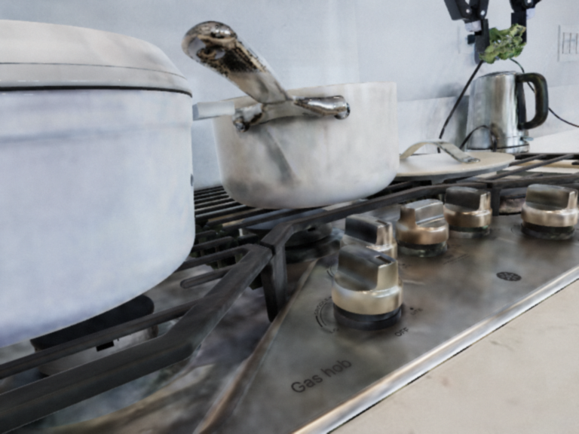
1. Tell me if the steel electric kettle located at (x=493, y=89) is nearer to the camera than 200 cm. (yes/no)
yes
2. If you measured straight from the spot at (x=28, y=288) to the spot at (x=167, y=53) with a ruler, what would you get? Roughly is fine.
Estimated: 58 cm.
3. Can you tell how far the hob grate located at (x=234, y=282) is from the camera? Roughly is fine.
That's 24 cm.
4. what depth is the white pot located at (x=306, y=132) at
Roughly is fine.
Depth: 37 cm.
5. Compute the depth of the green leafy vegetable located at (x=510, y=45) in camera coordinates. Roughly is fine.
50 cm, roughly.
6. From this vantage point, how far off is the spot at (x=203, y=331)? Roughly is fine.
It's 19 cm away.
7. Please report how much more distance separates the camera from the spot at (x=167, y=53) than from the spot at (x=28, y=288). Roughly is fine.
49 cm more distance.
